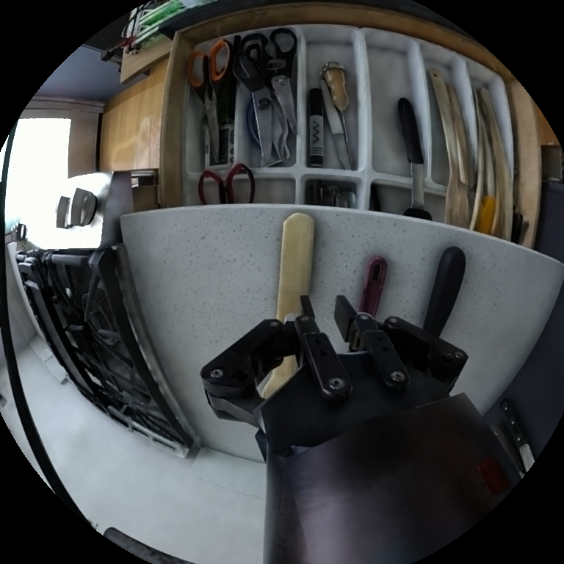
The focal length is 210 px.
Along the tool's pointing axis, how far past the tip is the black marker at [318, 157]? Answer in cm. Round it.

The black marker at [318, 157]: 16 cm.

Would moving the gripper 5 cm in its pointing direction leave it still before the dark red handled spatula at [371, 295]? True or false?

False

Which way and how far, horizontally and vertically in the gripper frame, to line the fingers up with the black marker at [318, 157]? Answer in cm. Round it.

Go 2 cm right and 16 cm up.

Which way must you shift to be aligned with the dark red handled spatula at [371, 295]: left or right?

Right!

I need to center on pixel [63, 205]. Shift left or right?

Going by the photo, left.

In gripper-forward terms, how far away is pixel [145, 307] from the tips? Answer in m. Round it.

Still 0.09 m.

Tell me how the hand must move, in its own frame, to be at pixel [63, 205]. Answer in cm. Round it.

Move the gripper 37 cm left, 13 cm up and 7 cm forward.

